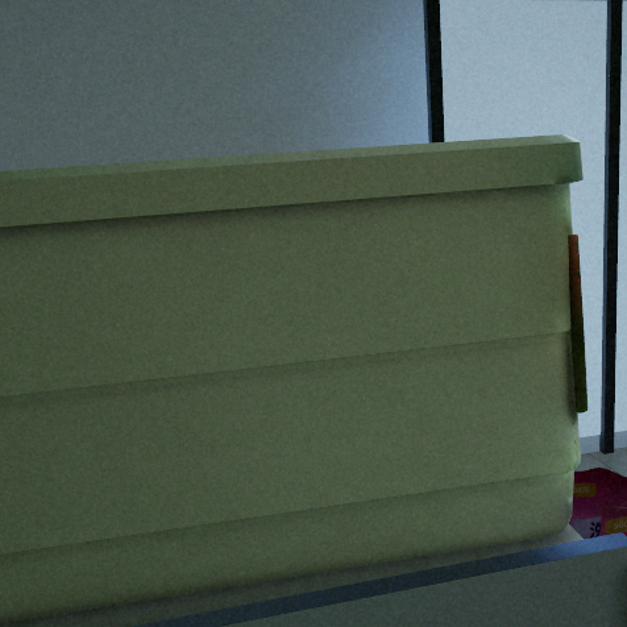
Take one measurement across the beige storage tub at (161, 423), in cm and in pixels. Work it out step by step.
Actual size: about 26.4 cm
Edges: (175, 159), (204, 591)
Size in the image = sqrt((204 - 175)^2 + (591 - 159)^2) = 433 px
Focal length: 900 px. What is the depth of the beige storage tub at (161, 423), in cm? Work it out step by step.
Distance from the camera = focal length * actual size / size in the image = 900 * 26.4 / 433 = 54.9 cm
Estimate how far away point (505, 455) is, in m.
0.601
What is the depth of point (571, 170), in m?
0.563
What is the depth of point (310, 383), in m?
0.551
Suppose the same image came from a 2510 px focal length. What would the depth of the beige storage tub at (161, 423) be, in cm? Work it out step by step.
Distance from the camera = focal length * actual size / size in the image = 2510 * 26.4 / 433 = 153.0 cm
